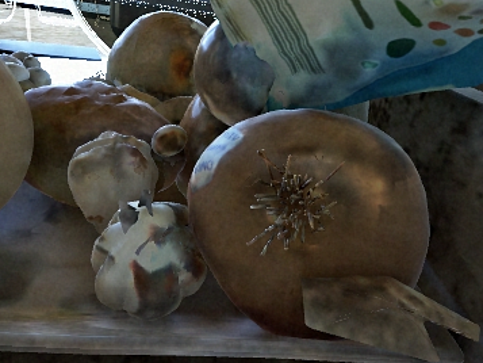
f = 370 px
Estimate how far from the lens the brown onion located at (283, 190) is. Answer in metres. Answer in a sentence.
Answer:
The brown onion located at (283, 190) appears at a camera distance of 0.108 m.
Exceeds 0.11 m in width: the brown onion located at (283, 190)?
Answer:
no
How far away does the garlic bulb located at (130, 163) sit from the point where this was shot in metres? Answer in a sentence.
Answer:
The camera depth at the garlic bulb located at (130, 163) is 0.165 m.
